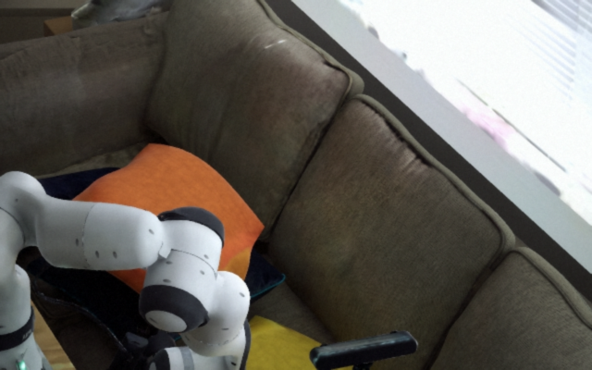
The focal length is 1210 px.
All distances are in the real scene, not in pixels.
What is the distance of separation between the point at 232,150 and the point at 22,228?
42.60 inches

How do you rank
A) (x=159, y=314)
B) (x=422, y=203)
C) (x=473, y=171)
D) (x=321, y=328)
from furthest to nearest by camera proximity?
(x=473, y=171)
(x=321, y=328)
(x=422, y=203)
(x=159, y=314)

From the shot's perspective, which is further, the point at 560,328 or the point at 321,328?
the point at 321,328

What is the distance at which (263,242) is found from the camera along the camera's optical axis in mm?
3095

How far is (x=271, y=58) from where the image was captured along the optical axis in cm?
300.5

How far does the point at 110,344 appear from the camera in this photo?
8.991ft

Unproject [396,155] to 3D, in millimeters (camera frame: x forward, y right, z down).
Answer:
(2709, 225, -65)

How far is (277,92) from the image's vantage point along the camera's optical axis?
9.722ft

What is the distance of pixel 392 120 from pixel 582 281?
60.0cm

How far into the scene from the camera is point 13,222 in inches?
78.33

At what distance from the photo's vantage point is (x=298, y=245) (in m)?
2.86

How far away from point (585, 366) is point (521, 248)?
30.1 centimetres

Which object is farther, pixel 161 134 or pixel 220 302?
pixel 161 134

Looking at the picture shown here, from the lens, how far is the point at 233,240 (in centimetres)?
268.3

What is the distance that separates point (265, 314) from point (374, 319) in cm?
30.8

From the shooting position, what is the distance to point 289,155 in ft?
9.63

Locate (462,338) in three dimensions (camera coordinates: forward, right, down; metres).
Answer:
(2.491, 0.344, 0.315)

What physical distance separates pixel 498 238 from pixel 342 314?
0.43 metres

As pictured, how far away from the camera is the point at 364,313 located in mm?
2685

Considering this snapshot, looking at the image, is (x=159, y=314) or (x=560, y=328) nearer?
(x=159, y=314)

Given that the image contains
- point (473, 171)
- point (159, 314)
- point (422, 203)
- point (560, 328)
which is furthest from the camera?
point (473, 171)

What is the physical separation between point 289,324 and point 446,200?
1.657ft

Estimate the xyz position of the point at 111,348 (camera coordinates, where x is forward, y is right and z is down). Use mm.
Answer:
(2733, -417, 369)
